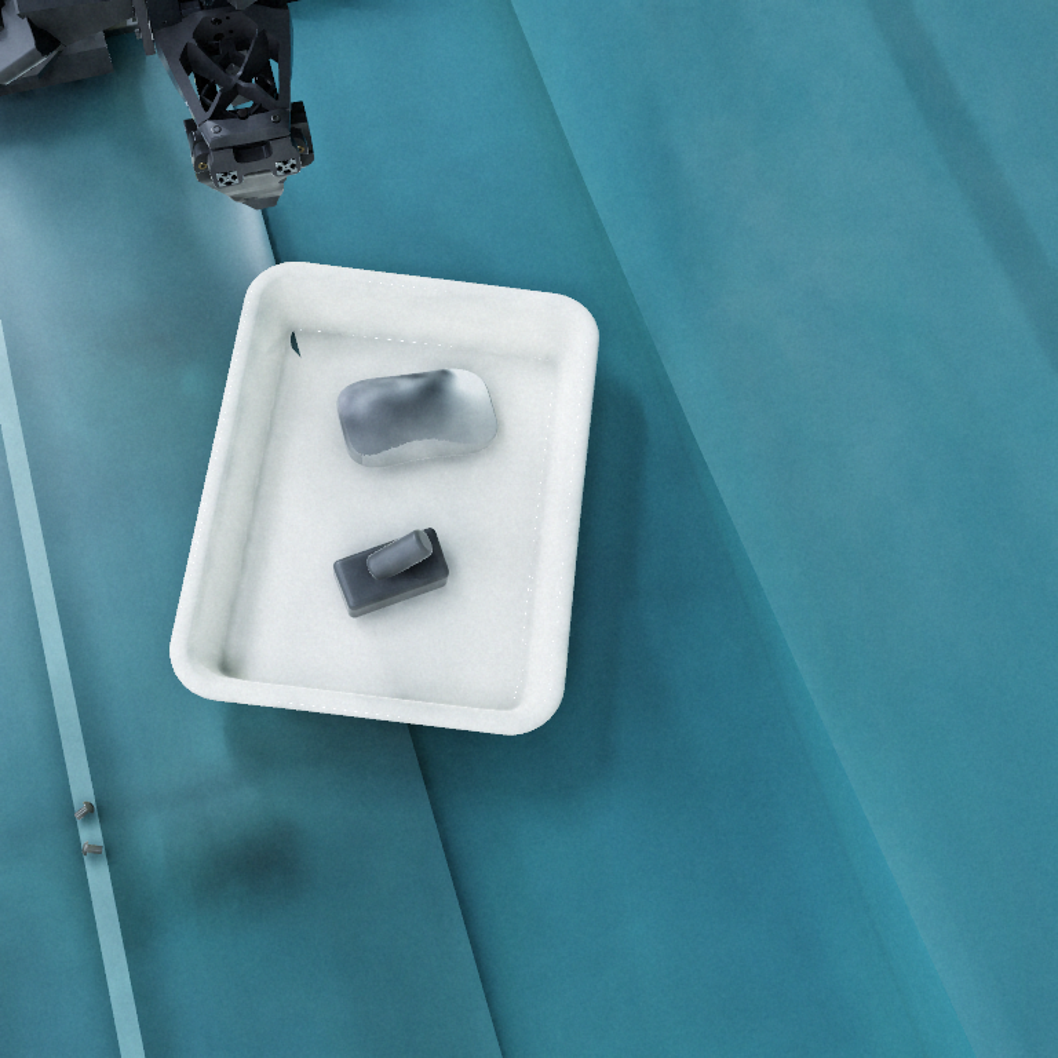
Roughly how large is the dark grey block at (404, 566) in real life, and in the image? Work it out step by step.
Actual span ≈ 6.6 cm
Edges: (339, 590), (443, 553)
Apparent span = √((443 - 339)² + (590 - 553)²) = 110 px
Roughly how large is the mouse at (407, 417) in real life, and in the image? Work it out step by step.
Actual span ≈ 9.8 cm
Edges: (340, 428), (493, 405)
Apparent span = √((493 - 340)² + (428 - 405)²) = 155 px
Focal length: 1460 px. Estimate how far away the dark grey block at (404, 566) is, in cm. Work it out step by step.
Depth = focal length × actual span / apparent span = 1460 × 6.6 / 110 = 87.6 cm
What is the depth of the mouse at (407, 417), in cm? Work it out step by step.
Depth = focal length × actual span / apparent span = 1460 × 9.8 / 155 = 92.3 cm
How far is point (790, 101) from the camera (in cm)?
71.4
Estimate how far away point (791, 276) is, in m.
0.77
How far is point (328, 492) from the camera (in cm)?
91.0
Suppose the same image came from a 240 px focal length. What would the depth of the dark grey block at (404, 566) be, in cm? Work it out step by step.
Depth = focal length × actual span / apparent span = 240 × 6.6 / 110 = 14.4 cm
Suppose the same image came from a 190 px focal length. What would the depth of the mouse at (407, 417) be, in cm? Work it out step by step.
Depth = focal length × actual span / apparent span = 190 × 9.8 / 155 = 12.0 cm
